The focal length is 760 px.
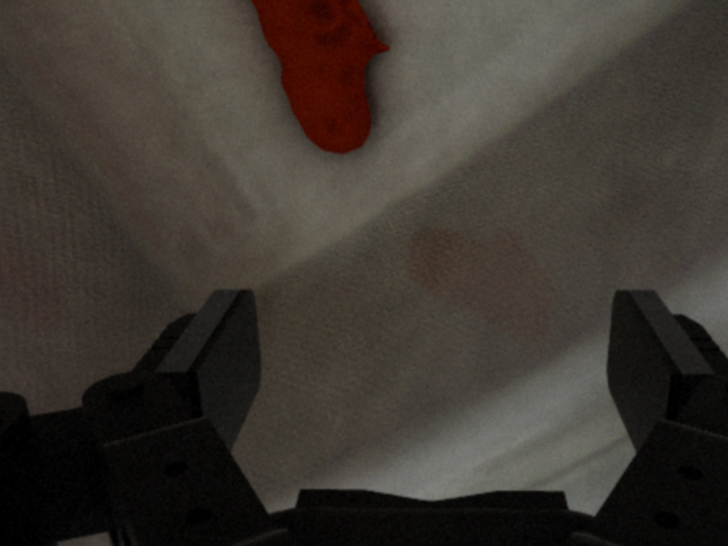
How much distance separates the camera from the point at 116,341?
1.089 ft

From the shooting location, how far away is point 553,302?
247mm

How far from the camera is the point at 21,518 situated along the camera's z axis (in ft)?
0.350

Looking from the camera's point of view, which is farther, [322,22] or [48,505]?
[322,22]

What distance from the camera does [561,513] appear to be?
8.2cm

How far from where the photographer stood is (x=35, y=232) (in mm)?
321

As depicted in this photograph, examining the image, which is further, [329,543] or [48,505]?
[48,505]

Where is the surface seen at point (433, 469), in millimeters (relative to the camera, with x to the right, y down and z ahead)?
(22, 61, 233)

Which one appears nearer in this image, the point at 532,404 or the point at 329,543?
the point at 329,543

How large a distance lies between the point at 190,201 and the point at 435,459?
0.734ft

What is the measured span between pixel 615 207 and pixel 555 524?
20.2 centimetres

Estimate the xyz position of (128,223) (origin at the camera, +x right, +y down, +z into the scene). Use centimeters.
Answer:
(-11.4, -2.4, 37.8)

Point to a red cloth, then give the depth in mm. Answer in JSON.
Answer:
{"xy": [313, 68], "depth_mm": 366}

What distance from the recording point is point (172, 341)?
137mm

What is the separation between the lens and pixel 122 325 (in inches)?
13.39

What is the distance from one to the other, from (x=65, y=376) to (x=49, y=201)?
83 millimetres

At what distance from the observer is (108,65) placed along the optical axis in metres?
0.385

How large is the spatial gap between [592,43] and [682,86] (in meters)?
0.081
